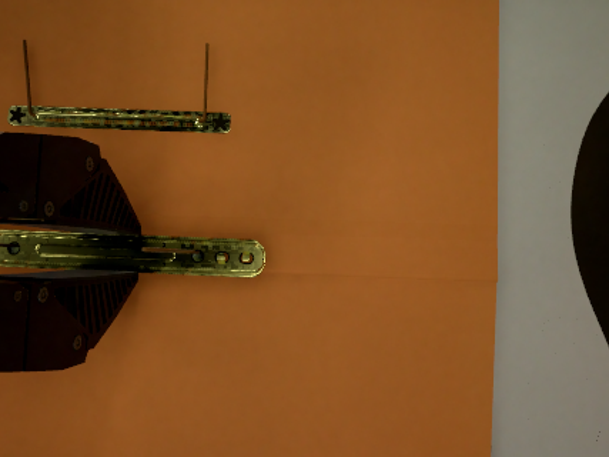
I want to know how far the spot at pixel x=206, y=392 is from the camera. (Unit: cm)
20.4
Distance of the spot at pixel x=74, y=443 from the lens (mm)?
204
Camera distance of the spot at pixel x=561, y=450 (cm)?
20.0
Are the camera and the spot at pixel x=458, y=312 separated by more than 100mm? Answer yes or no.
Yes
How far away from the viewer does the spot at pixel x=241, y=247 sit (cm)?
20.0
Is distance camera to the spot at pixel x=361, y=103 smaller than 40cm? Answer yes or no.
Yes
